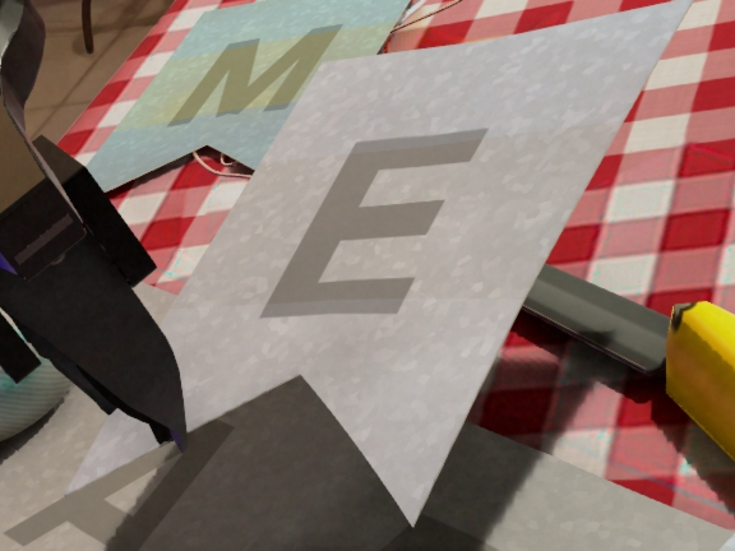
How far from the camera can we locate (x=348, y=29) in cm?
69.0

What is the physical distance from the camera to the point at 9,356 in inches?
14.27

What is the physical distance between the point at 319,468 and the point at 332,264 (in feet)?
0.207

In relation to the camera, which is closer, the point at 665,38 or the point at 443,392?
the point at 443,392

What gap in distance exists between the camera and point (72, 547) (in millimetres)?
483

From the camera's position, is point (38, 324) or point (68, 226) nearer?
point (68, 226)

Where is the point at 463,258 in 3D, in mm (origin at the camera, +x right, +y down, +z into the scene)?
(23, -4, 415)

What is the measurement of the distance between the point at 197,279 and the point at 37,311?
4.17 inches

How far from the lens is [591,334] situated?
467mm

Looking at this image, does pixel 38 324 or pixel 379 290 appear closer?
pixel 38 324

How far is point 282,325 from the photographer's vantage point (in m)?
0.435

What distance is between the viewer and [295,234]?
0.460 meters

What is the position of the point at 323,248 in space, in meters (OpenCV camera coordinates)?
(-0.012, -0.007, 0.449)

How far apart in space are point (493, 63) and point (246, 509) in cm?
13.9

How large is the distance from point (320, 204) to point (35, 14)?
11.6 cm

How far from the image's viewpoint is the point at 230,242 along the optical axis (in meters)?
0.473

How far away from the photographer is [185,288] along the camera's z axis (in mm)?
468
